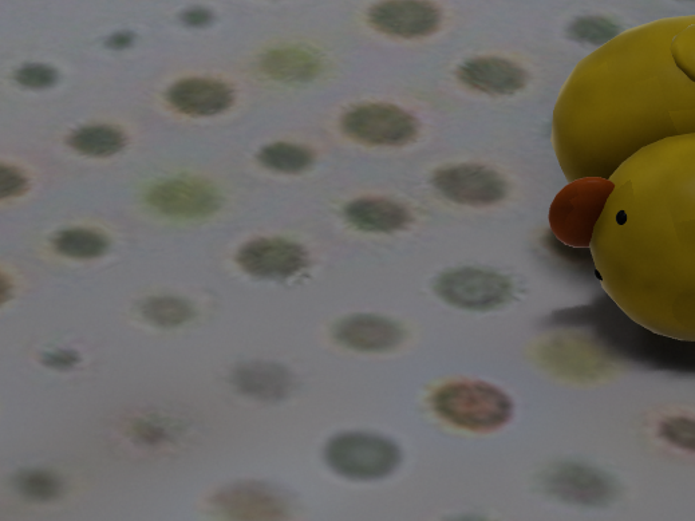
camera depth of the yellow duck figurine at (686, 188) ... 54.0cm
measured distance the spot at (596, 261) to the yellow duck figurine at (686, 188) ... 1.4cm
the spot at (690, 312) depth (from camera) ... 54.3cm
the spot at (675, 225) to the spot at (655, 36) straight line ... 2.5cm
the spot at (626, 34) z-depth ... 55.7cm
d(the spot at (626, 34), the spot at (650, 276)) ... 3.0cm
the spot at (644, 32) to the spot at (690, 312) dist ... 3.2cm
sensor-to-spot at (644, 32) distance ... 55.4cm
